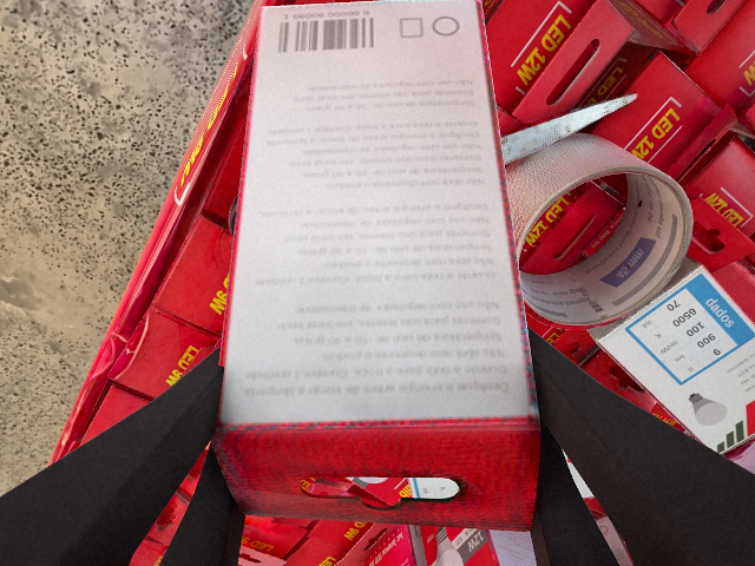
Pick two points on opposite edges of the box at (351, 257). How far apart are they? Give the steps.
Real size ≈ 5.7 cm
Opposite edges: (231, 250), (518, 267)
Size in the image = √((518 − 231)² + (267 − 250)²) = 288 px
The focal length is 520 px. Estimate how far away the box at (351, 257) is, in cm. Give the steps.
Distance from the camera = focal length × real size ÷ size in the image = 520 × 5.7 ÷ 288 = 10.3 cm
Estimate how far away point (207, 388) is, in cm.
8.6
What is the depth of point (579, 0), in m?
0.219
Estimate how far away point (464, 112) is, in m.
0.116
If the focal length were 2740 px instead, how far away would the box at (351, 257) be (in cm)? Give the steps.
Distance from the camera = focal length × real size ÷ size in the image = 2740 × 5.7 ÷ 288 = 54.2 cm
